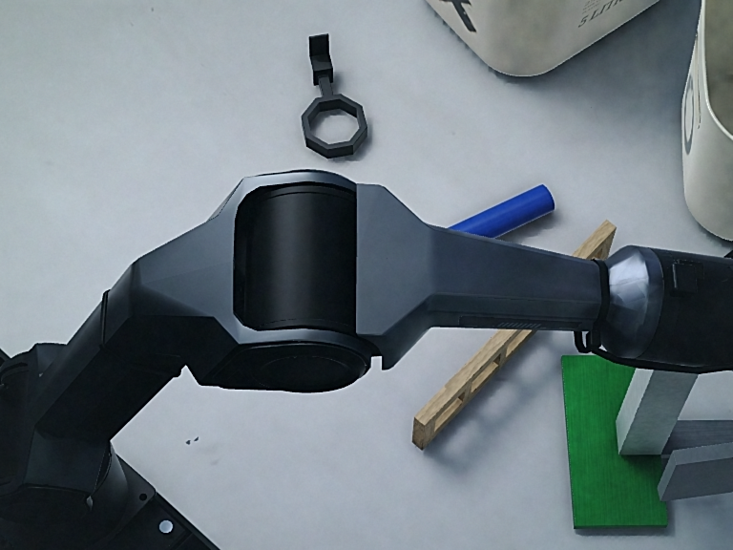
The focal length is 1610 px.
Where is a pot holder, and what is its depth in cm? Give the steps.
Position in the image: (353, 107)
Edges: (314, 35), (341, 156)
Span in pixels = sqrt((341 - 314)^2 + (156 - 35)^2) = 124 px
True span ≈ 9.8 cm
Distance from the camera = focal length * true span / span in pixels = 1610 * 9.8 / 124 = 127.2 cm
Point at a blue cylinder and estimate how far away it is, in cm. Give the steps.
Position in the image: (492, 222)
Edges: (496, 204), (509, 231)
Span in pixels = sqrt((509 - 496)^2 + (231 - 204)^2) = 30 px
True span ≈ 2.3 cm
Distance from the camera = focal length * true span / span in pixels = 1610 * 2.3 / 30 = 123.4 cm
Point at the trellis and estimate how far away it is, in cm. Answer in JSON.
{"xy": [516, 338], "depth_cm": 117.9}
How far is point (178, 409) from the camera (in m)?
1.17
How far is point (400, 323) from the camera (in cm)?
75.1
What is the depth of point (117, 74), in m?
1.30
